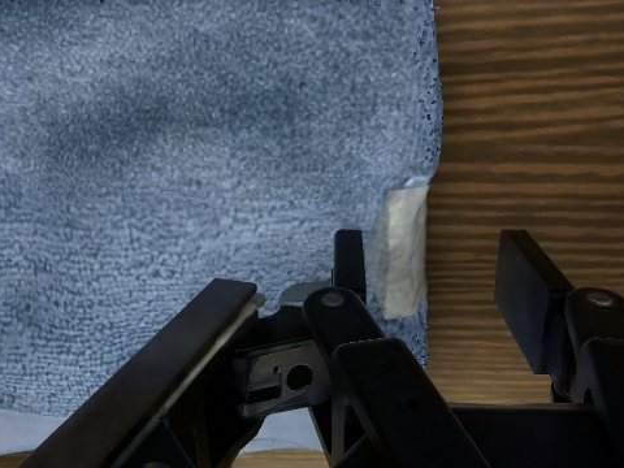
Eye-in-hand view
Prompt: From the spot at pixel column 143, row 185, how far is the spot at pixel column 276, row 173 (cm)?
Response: 3.7 centimetres.

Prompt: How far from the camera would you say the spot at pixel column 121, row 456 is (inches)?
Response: 3.2 inches.

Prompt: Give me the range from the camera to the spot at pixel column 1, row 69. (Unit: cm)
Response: 16.5 centimetres.

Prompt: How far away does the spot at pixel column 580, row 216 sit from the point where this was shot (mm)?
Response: 204 millimetres.

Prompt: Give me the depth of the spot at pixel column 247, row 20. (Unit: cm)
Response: 15.7 centimetres.

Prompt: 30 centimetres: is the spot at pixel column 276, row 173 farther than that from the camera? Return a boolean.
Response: False

